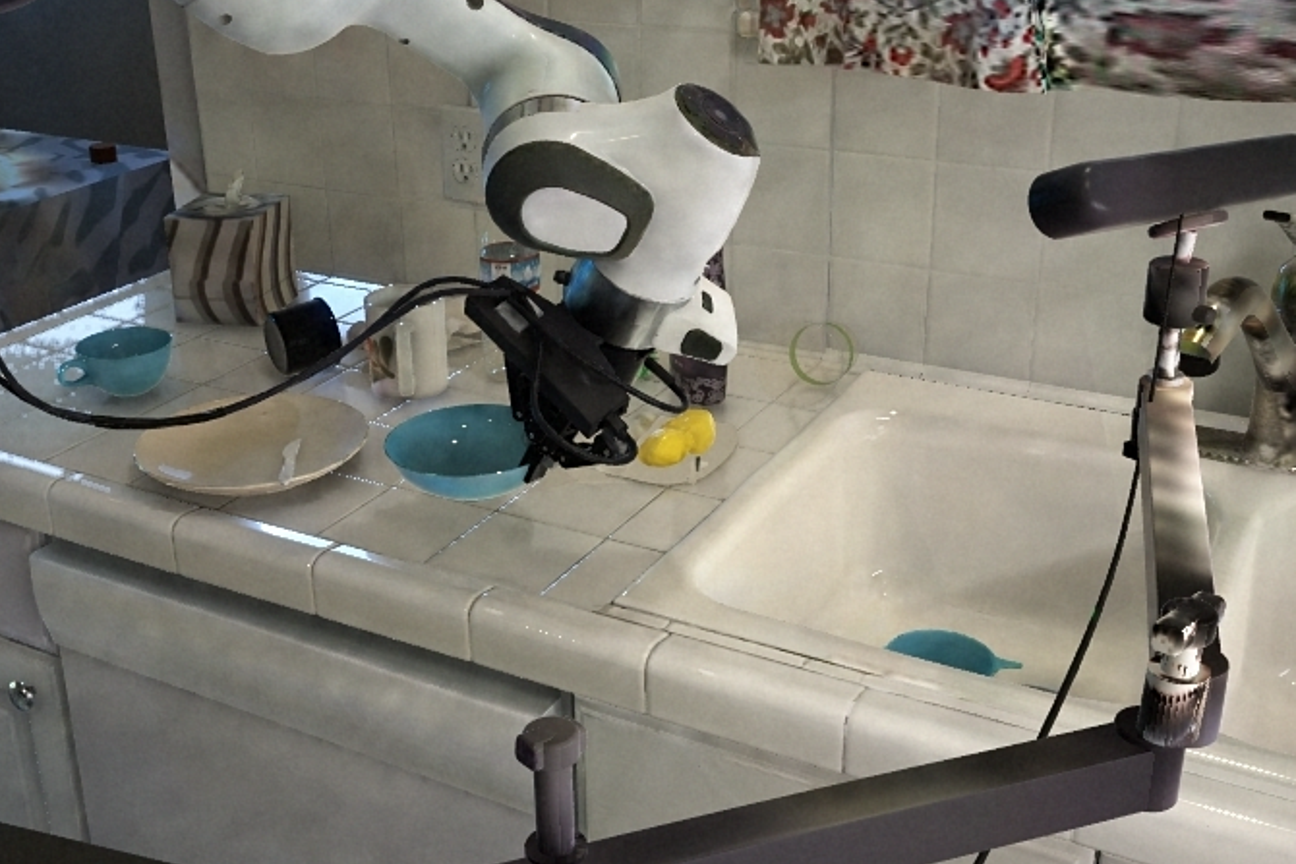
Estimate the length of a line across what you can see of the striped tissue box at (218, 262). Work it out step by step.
Actual size ≈ 15.0 cm
Endpoints: (170, 267), (293, 255)
Apparent size = √((293 − 170)² + (267 − 255)²) = 124 px
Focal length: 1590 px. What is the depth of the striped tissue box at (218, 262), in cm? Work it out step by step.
Depth = focal length × actual size / apparent size = 1590 × 15.0 / 124 = 192.3 cm
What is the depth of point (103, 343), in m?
1.695
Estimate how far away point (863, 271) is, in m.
1.649
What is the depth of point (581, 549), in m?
1.319
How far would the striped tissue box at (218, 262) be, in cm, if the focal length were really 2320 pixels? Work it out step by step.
Depth = focal length × actual size / apparent size = 2320 × 15.0 / 124 = 280.6 cm
